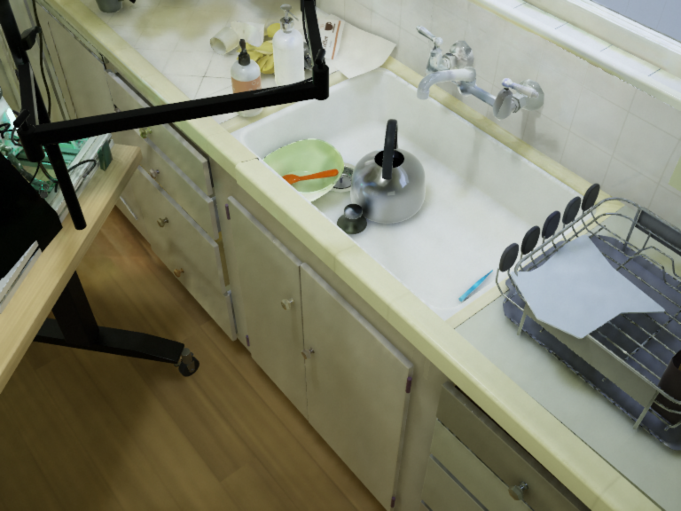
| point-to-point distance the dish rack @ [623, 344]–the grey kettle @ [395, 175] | 0.6 m |
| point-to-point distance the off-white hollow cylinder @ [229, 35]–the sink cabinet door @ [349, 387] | 0.9 m |
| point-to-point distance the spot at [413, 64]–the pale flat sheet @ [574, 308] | 0.9 m |
